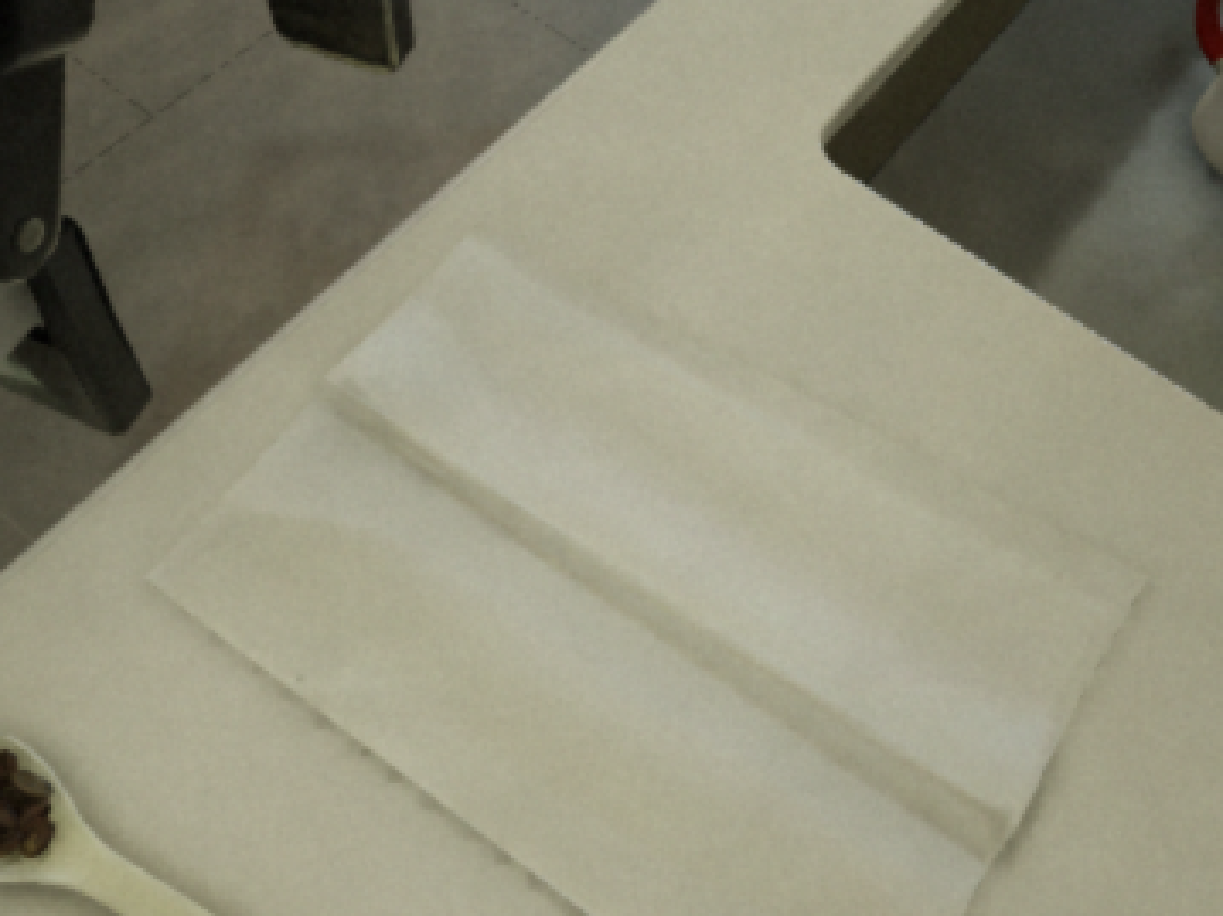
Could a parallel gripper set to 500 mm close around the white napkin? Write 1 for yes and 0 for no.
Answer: 1
